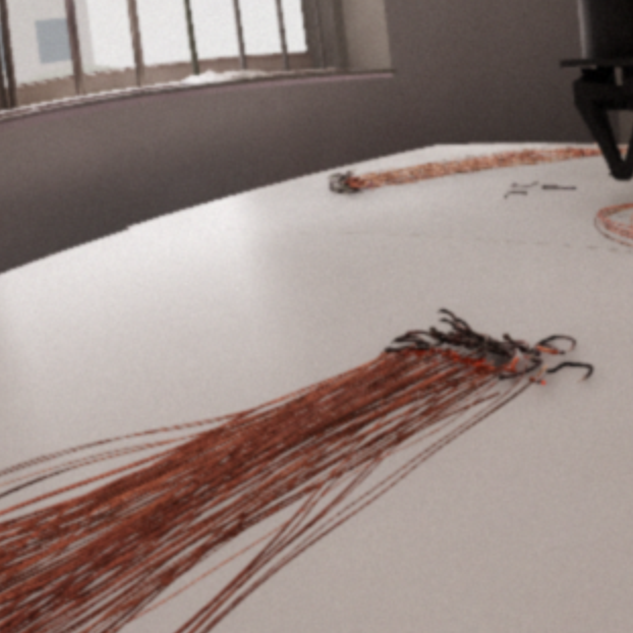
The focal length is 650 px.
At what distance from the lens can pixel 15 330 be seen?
393 millimetres

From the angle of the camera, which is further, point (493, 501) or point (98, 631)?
point (493, 501)

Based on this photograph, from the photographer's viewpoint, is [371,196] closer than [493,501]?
No

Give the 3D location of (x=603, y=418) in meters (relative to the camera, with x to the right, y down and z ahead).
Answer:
(0.089, 0.031, 0.187)

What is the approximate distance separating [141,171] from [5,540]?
2.951ft

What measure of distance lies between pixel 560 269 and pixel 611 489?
204mm

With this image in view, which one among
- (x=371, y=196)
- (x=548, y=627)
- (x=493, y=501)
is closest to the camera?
(x=548, y=627)

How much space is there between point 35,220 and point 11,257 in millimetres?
64

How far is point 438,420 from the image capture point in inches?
7.96

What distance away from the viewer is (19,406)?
273 millimetres

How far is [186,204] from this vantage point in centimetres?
107.8

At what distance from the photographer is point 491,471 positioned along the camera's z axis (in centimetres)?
17.2

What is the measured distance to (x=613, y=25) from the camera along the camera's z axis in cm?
43.1

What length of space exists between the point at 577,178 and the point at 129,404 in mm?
529

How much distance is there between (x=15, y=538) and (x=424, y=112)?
5.082 ft

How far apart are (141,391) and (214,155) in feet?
2.971

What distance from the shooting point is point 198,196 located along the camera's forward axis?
1.095m

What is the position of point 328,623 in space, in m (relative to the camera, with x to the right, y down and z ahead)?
(0.001, 0.065, 0.129)

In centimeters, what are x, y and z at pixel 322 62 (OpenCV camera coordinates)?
(0.4, -60.7, 147.8)

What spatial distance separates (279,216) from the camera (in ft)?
2.007

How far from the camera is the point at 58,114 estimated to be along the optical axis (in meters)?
0.879

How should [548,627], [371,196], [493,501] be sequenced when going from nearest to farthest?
[548,627]
[493,501]
[371,196]
